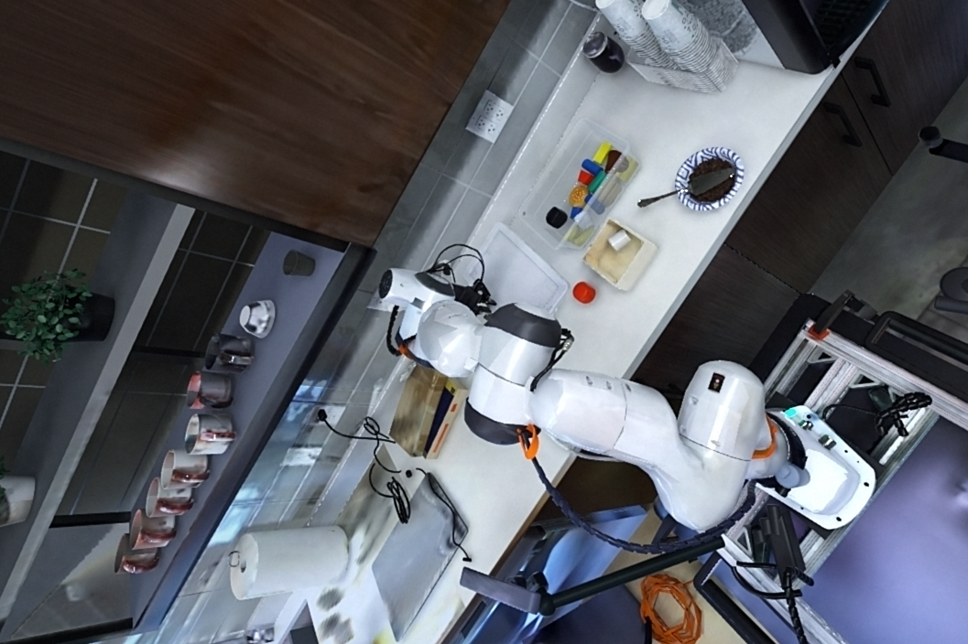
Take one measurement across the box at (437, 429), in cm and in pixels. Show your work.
Physical size ≈ 25.6 cm
Endpoints: (424, 458), (459, 381)
Size in pixels = √((459 − 424)² + (458 − 381)²) = 85 px
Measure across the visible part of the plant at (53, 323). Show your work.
Physical size ≈ 13.2 cm
Endpoints: (41, 353), (71, 284)
Size in pixels = √((71 − 41)² + (353 − 284)²) = 75 px
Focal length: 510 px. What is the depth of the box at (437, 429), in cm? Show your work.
Depth = focal length × physical size / size in pixels = 510 × 25.6 / 85 = 153.6 cm
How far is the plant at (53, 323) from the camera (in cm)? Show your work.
Depth = focal length × physical size / size in pixels = 510 × 13.2 / 75 = 89.8 cm
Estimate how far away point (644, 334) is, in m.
1.217
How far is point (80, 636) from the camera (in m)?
1.145
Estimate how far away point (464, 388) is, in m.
1.578
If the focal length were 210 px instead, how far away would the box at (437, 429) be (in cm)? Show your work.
Depth = focal length × physical size / size in pixels = 210 × 25.6 / 85 = 63.2 cm
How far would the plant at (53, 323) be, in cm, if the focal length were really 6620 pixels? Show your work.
Depth = focal length × physical size / size in pixels = 6620 × 13.2 / 75 = 1165.1 cm
